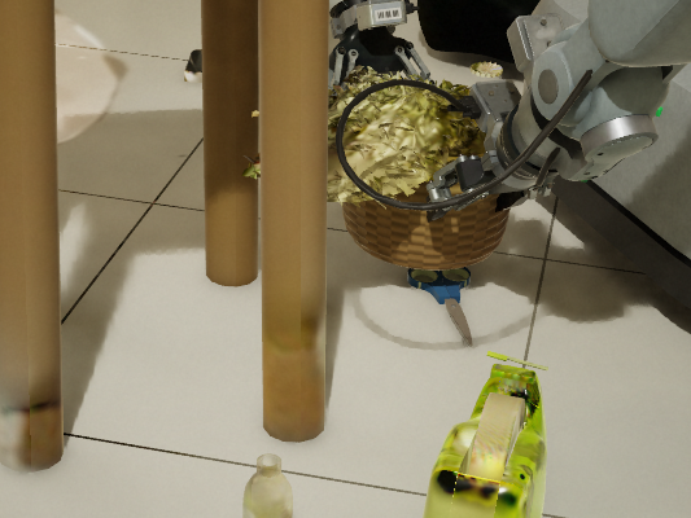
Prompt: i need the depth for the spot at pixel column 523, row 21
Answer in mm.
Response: 1187 millimetres

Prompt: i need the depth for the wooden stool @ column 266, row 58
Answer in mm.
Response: 1083 millimetres

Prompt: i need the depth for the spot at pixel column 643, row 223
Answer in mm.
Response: 1426 millimetres

